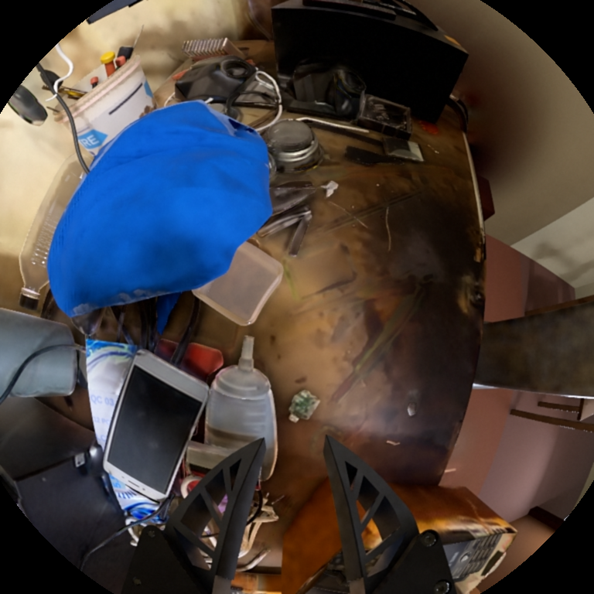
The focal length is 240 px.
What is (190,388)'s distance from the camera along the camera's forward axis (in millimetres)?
170

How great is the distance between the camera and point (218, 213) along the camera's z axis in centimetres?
12.2

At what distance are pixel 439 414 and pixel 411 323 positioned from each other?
99 mm

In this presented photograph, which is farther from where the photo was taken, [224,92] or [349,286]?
[224,92]

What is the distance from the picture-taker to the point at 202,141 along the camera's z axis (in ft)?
0.46

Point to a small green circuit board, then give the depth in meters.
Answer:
(306,403), 0.188 meters

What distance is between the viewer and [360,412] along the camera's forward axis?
18.9 cm

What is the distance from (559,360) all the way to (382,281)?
0.23m

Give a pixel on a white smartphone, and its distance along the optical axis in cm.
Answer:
[143,439], 15.5 cm

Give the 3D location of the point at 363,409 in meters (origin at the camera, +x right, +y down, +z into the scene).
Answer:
(0.059, 0.099, 0.190)

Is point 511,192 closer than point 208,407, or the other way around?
point 208,407

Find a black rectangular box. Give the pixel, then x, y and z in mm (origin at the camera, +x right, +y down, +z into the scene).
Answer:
(404, 63), at (139, -302, 183)

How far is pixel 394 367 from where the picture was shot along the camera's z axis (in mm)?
197

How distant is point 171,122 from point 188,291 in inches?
5.97

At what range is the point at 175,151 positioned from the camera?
0.13 meters

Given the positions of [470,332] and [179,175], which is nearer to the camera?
[179,175]

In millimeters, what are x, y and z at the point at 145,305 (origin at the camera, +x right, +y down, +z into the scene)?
(-149, 8, 205)

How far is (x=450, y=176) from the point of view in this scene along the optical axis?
242 mm

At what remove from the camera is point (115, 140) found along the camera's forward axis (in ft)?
0.46

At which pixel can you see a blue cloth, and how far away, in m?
(150, 231), 0.107 m

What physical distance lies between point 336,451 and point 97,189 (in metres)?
0.21
